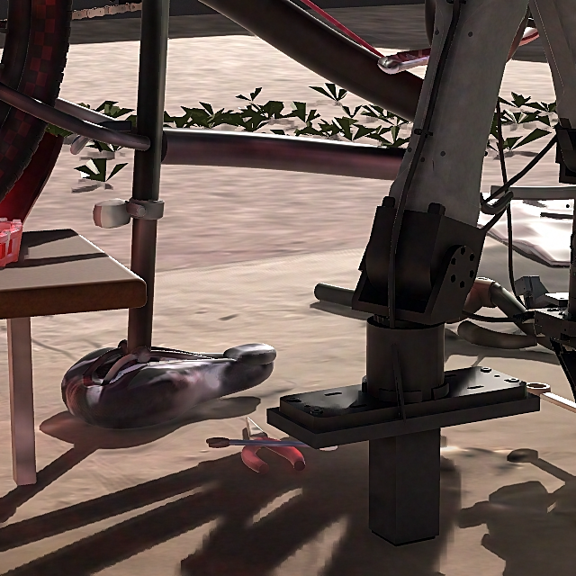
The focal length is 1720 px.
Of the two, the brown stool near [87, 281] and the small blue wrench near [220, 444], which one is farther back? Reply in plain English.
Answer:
The small blue wrench is the more distant one.
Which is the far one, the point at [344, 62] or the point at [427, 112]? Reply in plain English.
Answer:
The point at [344, 62], it's more distant.
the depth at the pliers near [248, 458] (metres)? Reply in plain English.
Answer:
Estimated at 1.58 m.
